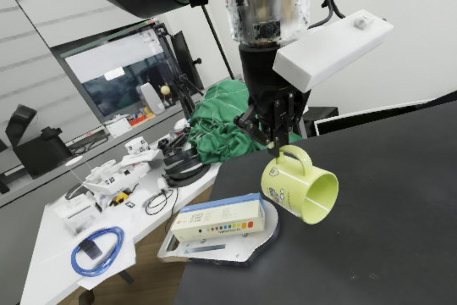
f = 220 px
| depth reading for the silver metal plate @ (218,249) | 45.4 cm. |
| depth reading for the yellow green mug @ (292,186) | 32.9 cm. |
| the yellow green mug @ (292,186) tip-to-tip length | 12.5 cm. |
